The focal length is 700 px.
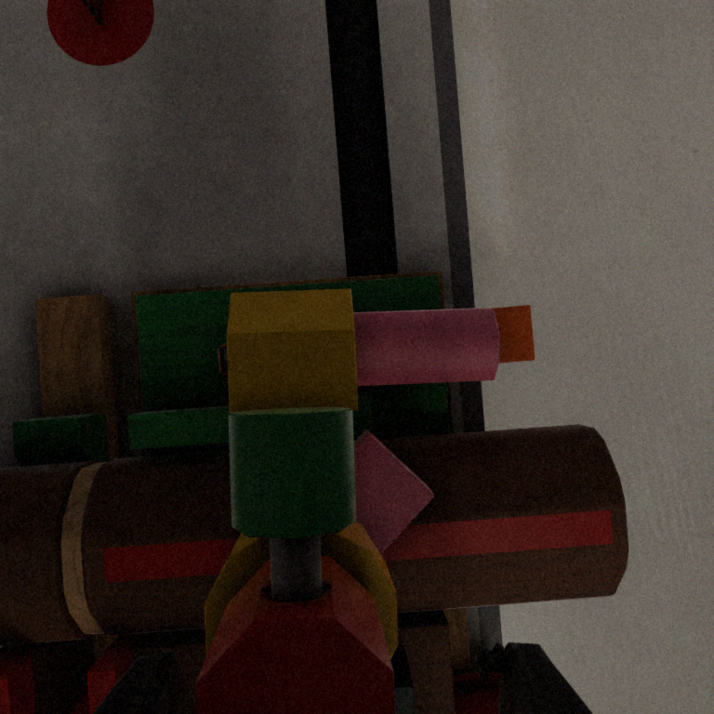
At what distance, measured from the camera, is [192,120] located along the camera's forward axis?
224 mm

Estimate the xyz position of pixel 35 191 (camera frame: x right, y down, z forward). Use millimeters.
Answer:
(-102, -52, 223)

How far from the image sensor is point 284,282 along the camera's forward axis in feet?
0.702

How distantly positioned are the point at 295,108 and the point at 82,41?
2.79 inches

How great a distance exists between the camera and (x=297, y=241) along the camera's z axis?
22.4cm

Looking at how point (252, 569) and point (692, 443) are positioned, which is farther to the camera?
point (692, 443)

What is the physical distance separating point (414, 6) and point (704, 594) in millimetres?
263

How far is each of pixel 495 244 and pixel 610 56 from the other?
0.315 feet

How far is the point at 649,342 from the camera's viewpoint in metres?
0.303

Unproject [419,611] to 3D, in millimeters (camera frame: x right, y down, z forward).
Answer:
(16, 66, 181)

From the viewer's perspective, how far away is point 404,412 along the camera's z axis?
0.194m

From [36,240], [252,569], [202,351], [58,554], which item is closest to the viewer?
[252,569]

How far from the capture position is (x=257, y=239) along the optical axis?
22.4 cm

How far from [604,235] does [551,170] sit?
36 mm

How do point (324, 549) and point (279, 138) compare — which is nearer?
point (324, 549)

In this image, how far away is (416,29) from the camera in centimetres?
22.6

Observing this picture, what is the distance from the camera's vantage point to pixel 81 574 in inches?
6.50
